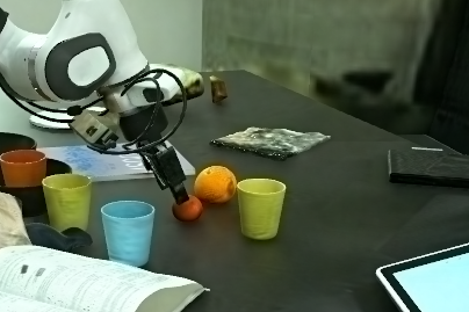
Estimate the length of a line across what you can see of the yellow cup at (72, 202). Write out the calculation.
Physical size ≈ 6.7 cm
Edge pixels: (46, 202), (90, 202)
Apparent size = 90 - 46 = 44 px
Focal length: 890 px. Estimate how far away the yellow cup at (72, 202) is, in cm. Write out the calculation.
Depth = focal length × physical size / apparent size = 890 × 6.7 / 44 = 135.5 cm
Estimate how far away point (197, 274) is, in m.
1.296
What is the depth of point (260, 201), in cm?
138.4
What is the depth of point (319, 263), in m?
1.348
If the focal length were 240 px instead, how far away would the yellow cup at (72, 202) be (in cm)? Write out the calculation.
Depth = focal length × physical size / apparent size = 240 × 6.7 / 44 = 36.5 cm
